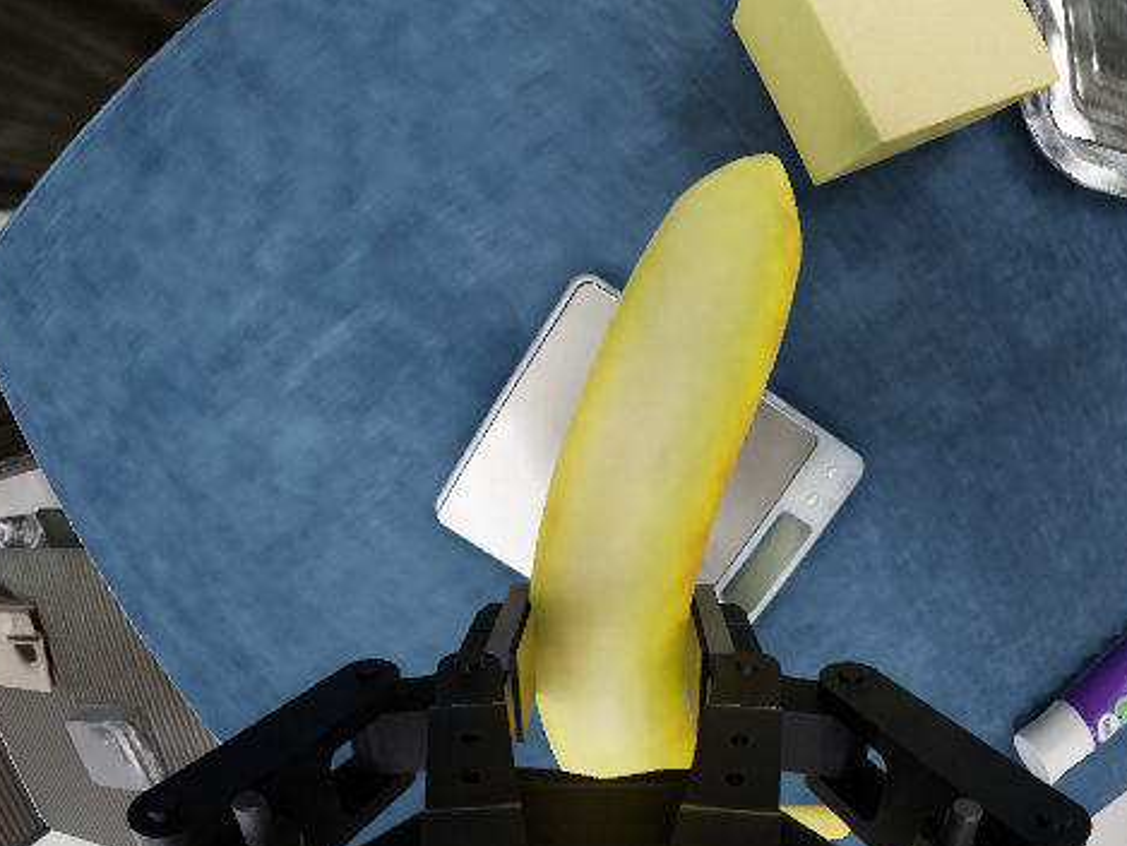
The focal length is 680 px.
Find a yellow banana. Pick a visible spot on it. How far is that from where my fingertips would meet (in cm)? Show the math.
Where the fingertips would meet: at (612, 631), depth ≈ 15.6 cm
Yellow banana: at (618, 690), depth ≈ 13.7 cm
Ahead = object depth - fingertip depth = 13.7 - 15.6 = -1.9 cm
Right of the fingertips ≈ 0.2 cm
Down from the fingertips ≈ 0.8 cm
Total distance = sqrt(ahead^2 + right^2 + down^2) = sqrt((-1.9)^2 + 0.2^2 + 0.8^2) = 2.1 cm
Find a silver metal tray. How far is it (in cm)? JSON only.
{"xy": [1120, 34], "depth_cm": 21.0}
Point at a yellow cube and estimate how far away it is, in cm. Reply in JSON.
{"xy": [873, 6], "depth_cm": 15.1}
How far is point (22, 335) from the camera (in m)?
0.234
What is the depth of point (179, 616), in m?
0.257
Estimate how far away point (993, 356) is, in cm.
23.7
